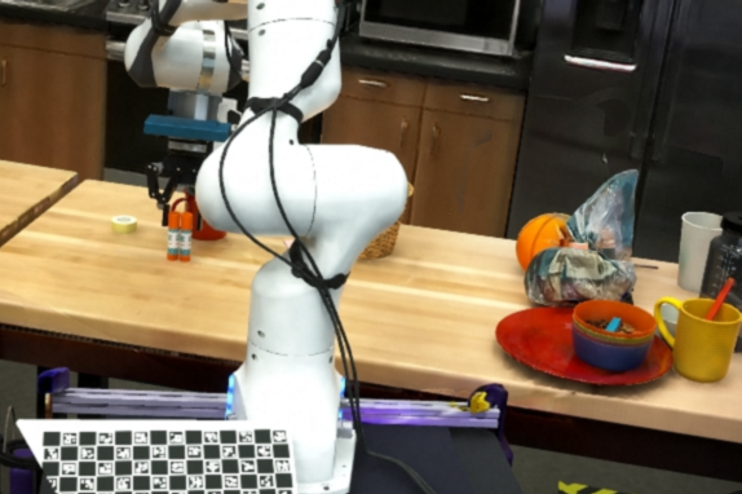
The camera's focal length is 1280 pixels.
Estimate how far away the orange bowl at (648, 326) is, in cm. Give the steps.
True size ≈ 11.9 cm
Edge pixels: (574, 312), (655, 325)
Size in the image = √((655 - 574)² + (325 - 312)²) = 82 px
Depth = focal length · true size / size in the image = 1280 · 11.9 / 82 = 185.8 cm
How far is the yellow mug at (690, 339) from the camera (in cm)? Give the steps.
True size ≈ 12.4 cm
Edge pixels: (682, 377), (701, 298)
Size in the image = √((701 - 682)² + (377 - 298)²) = 81 px
Depth = focal length · true size / size in the image = 1280 · 12.4 / 81 = 196.0 cm
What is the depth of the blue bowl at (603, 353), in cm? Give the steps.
True size ≈ 10.6 cm
Edge pixels: (572, 344), (646, 356)
Size in the image = √((646 - 572)² + (356 - 344)²) = 75 px
Depth = focal length · true size / size in the image = 1280 · 10.6 / 75 = 180.9 cm
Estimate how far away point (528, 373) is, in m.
1.86
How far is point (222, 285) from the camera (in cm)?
206.8
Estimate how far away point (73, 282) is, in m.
2.03
